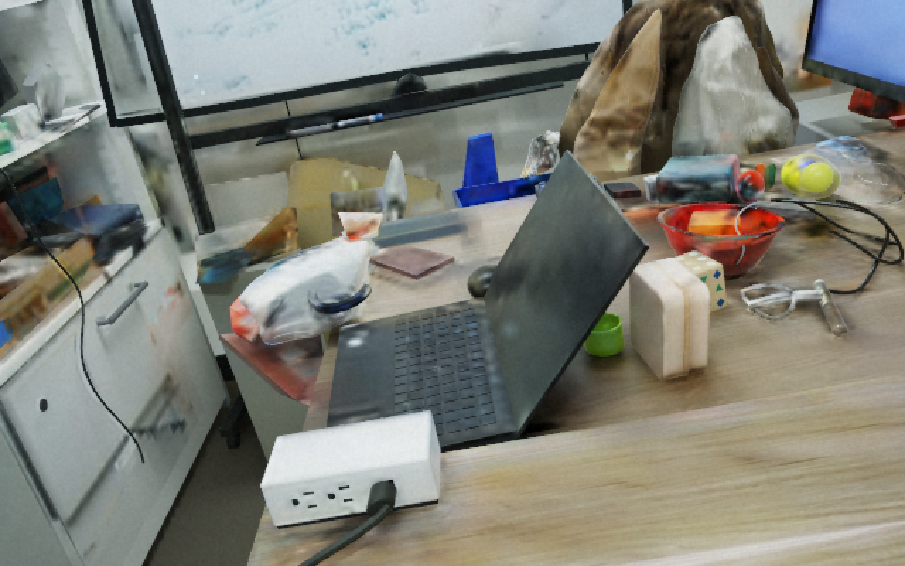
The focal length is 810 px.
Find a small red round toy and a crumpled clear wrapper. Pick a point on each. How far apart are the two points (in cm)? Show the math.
Small red round toy: at (761, 181), depth ≈ 119.3 cm
Crumpled clear wrapper: at (853, 180), depth ≈ 112.7 cm
Offset in the image plane ≈ 10.2 cm
Depth offset = 119.3 - 112.7 = 6.6 cm
Distance = √(offset in the image plane² + depth offset²) = √(10.2² + 6.6²) = 12.1 cm
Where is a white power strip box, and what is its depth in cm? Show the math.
Position in the image: (338, 470)
Opposite edges: (260, 486), (439, 456)
Apparent size = √((439 - 260)² + (486 - 456)²) = 181 px
Real size ≈ 14.7 cm
Depth = focal length · real size / apparent size = 810 · 14.7 / 181 = 65.8 cm
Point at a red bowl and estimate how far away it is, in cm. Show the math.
Position in the image: (734, 249)
Opposite edges: (668, 244), (773, 240)
Apparent size = √((773 - 668)² + (244 - 240)²) = 105 px
Real size ≈ 12.0 cm
Depth = focal length · real size / apparent size = 810 · 12.0 / 105 = 92.6 cm
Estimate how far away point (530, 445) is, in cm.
71.0
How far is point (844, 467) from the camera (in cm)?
61.1
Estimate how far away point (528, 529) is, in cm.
61.5
